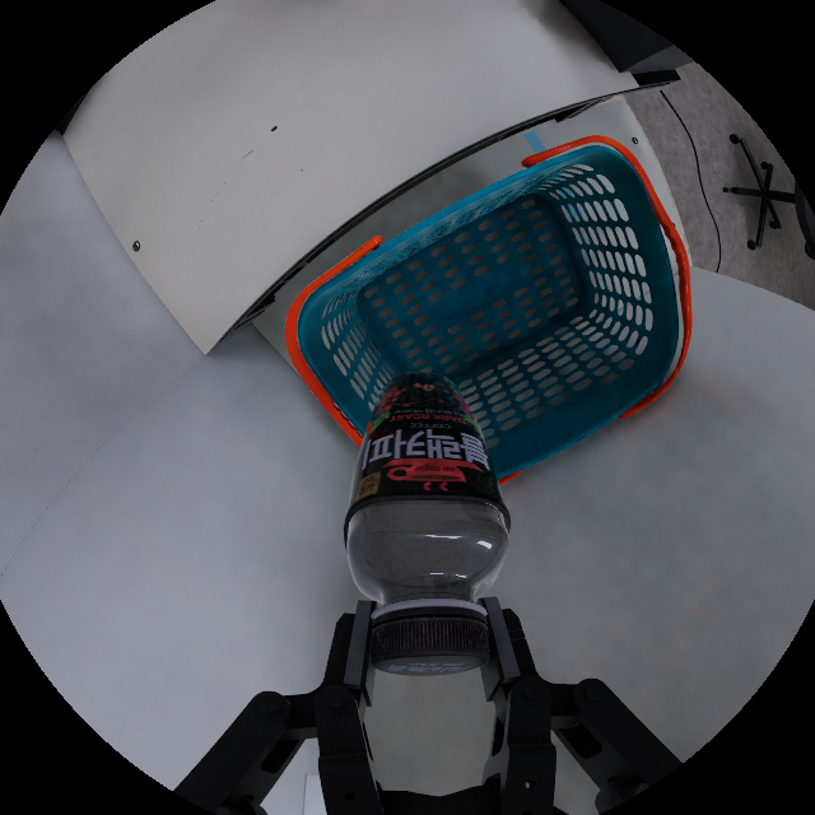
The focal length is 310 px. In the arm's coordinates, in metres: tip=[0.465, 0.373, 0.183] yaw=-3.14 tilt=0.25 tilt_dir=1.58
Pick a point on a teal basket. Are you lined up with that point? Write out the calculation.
Teal basket: pixel (513, 446)
Where the gripper would land: (417, 423)
Offset right in the picture ≈ 0.110 m
Offset up in the picture ≈ -0.084 m
Picture right, in the arm's axes = (cos(yaw), sin(yaw)) = (cos(-3.14), sin(-3.14)) = (-1.000, -0.002)
Picture up, in the arm's axes = (-sin(yaw), cos(yaw)) = (0.002, -1.000)
Move = offset right × picture right + offset up × picture up = 0.110 × (-1.000, -0.002) + (-0.084) × (0.002, -1.000) = (-0.110, 0.084) m
Target = tip + move = (0.465, 0.373) + (-0.110, 0.084) = (0.355, 0.457) m
Distance to move = √((-0.110)² + 0.084²) = 0.138 m
Lined up (within 0.02 m)? 0.138 ≥ 0.02, so no
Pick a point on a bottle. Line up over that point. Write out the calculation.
Bottle: pixel (448, 532)
Where the gripper would land: (417, 423)
Offset right in the picture ≈ 0.005 m
Offset up in the picture ≈ 0.037 m, ignoring height (the point only appears below the landing spot because of the viewpoint)
Picture right, in the arm's axes = (cos(yaw), sin(yaw)) = (cos(-3.14), sin(-3.14)) = (-1.000, -0.002)
Picture up, in the arm's axes = (-sin(yaw), cos(yaw)) = (0.002, -1.000)
Move = offset right × picture right + offset up × picture up = 0.005 × (-1.000, -0.002) + 0.037 × (0.002, -1.000) = (-0.005, -0.037) m
Target = tip + move = (0.465, 0.373) + (-0.005, -0.037) = (0.460, 0.336) m
Distance to move = √((-0.005)² + (-0.037)²) = 0.037 m
Already lined up (within 0.02 m)? 0.037 ≥ 0.02, so no
